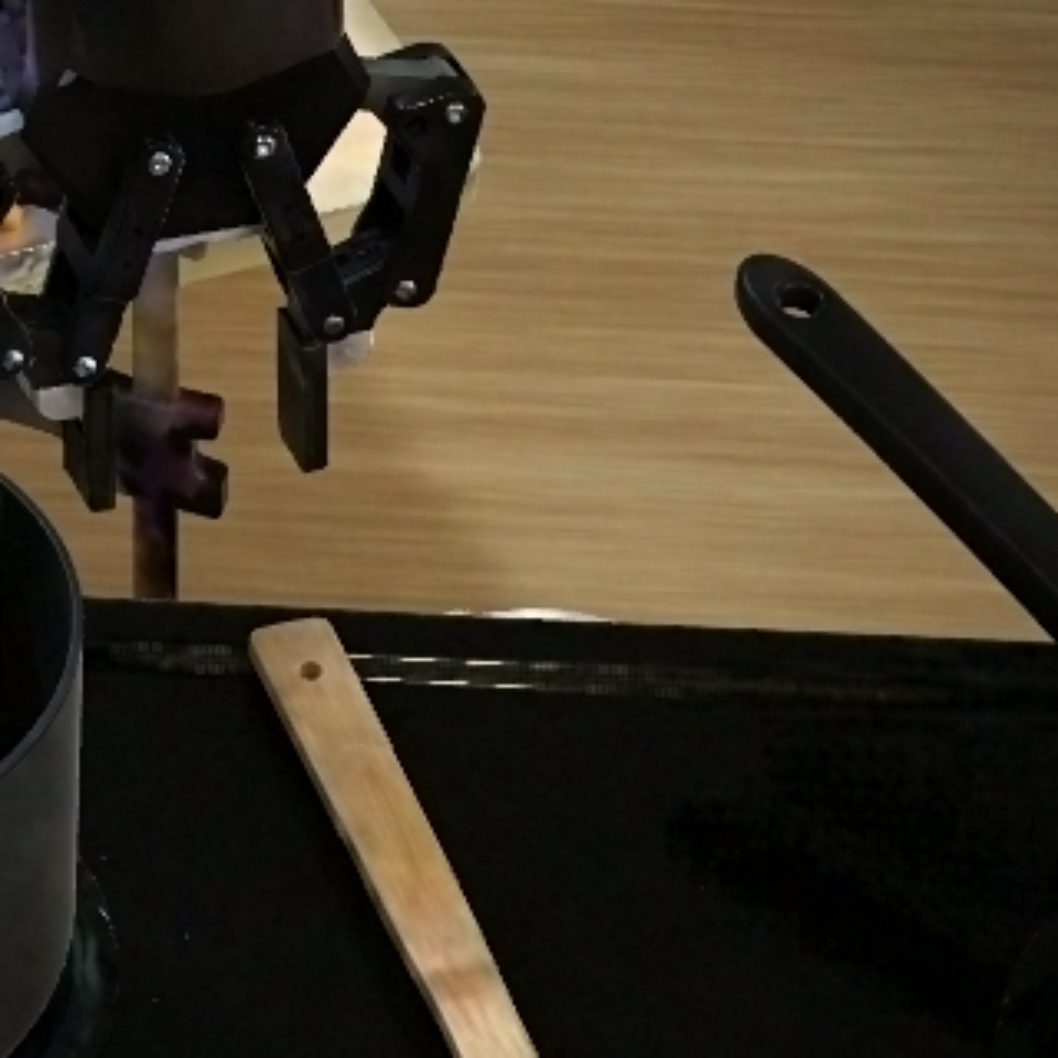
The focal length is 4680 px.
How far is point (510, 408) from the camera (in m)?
2.88
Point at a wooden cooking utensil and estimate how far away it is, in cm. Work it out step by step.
Position in the image: (365, 801)
Endpoints: (353, 864), (429, 826)
Size in pixels = √((429 - 353)² + (864 - 826)²) = 85 px
Physical size ≈ 2.4 cm
Distance = focal length · physical size / size in pixels = 4680 · 2.4 / 85 = 132.1 cm
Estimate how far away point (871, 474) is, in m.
2.84
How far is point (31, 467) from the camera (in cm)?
282.0
